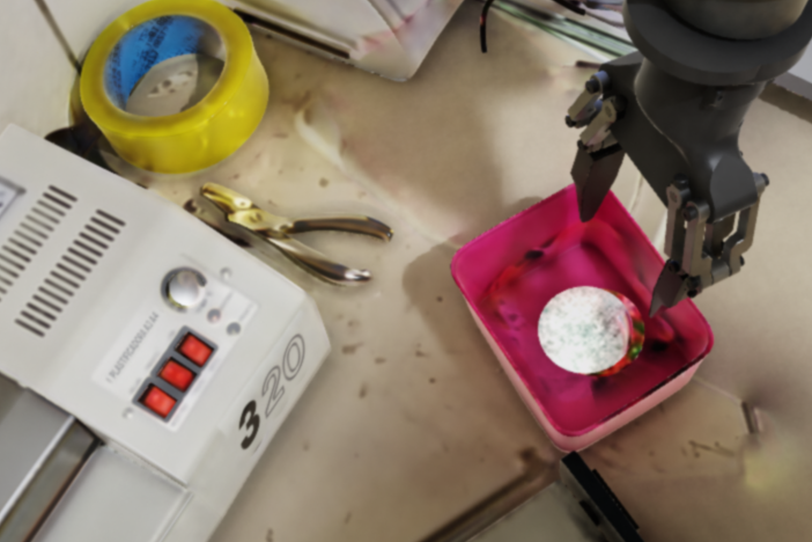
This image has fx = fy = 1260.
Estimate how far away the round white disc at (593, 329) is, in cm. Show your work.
Actual size ≈ 5.3 cm
Opposite edges: (538, 329), (632, 329)
Size in the image = 632 − 538 = 94 px
Depth = focal length × actual size ÷ size in the image = 1260 × 5.3 ÷ 94 = 71.0 cm
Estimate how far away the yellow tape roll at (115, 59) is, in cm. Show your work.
Actual size ≈ 11.0 cm
Opposite edges: (123, 12), (230, 154)
Size in the image = √((230 − 123)² + (154 − 12)²) = 178 px
Depth = focal length × actual size ÷ size in the image = 1260 × 11.0 ÷ 178 = 77.9 cm
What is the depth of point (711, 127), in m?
0.524
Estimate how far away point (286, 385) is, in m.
0.694
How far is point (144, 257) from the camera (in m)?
0.646
